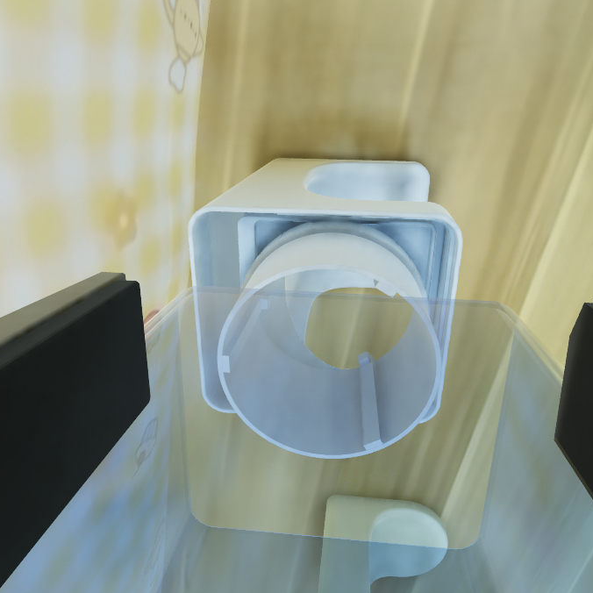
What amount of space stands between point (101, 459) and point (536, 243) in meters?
0.378

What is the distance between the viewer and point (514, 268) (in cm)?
37.1

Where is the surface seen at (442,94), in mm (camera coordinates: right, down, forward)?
(110, -153, 325)

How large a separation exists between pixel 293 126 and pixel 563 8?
0.206m

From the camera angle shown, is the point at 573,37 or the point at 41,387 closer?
the point at 41,387

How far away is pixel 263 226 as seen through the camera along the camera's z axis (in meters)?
0.204

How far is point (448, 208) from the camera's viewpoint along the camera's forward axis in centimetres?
35.8

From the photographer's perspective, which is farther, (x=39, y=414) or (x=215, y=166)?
(x=215, y=166)

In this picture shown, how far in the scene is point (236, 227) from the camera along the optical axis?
0.867ft

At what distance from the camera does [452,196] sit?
0.353 meters

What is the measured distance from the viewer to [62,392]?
2.22 inches

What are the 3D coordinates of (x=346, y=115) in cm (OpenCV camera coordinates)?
(3.9, -14.1, 33.9)

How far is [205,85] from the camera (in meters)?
0.343

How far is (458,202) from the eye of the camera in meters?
0.355

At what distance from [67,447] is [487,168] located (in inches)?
14.05

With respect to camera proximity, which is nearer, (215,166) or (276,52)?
(276,52)

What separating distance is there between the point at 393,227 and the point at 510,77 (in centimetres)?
21.0
